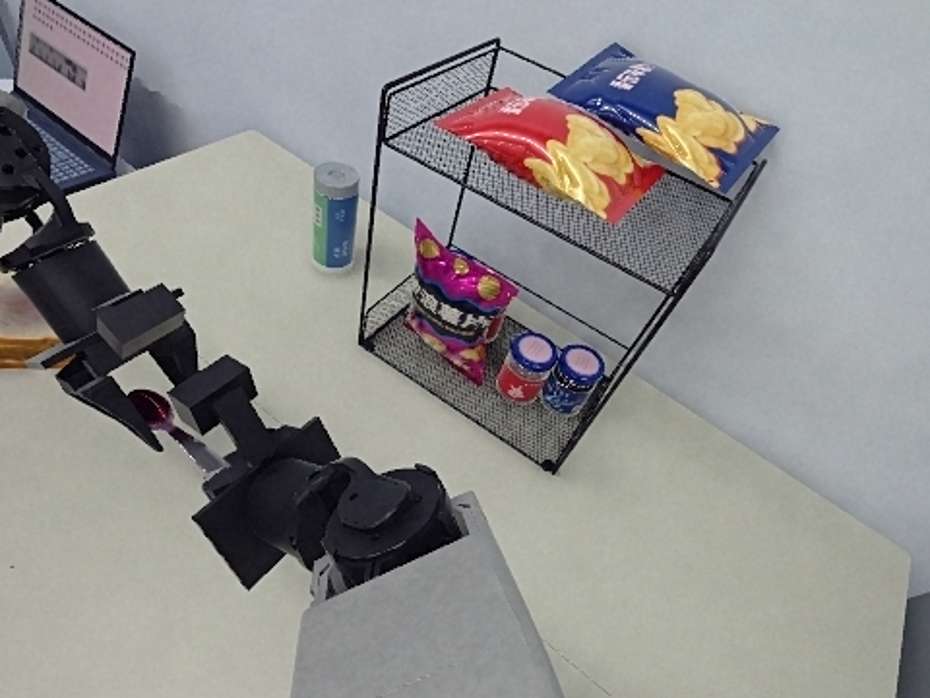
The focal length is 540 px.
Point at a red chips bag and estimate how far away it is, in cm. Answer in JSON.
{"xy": [533, 136], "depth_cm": 45.0}
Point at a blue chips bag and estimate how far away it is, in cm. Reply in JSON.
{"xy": [712, 123], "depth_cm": 48.1}
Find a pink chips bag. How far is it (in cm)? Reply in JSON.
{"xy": [438, 317], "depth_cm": 63.5}
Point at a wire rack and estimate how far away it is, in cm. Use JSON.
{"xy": [698, 268], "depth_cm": 40.0}
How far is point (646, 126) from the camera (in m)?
0.482
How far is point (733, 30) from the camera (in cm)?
50.5
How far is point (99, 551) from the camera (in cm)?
51.3
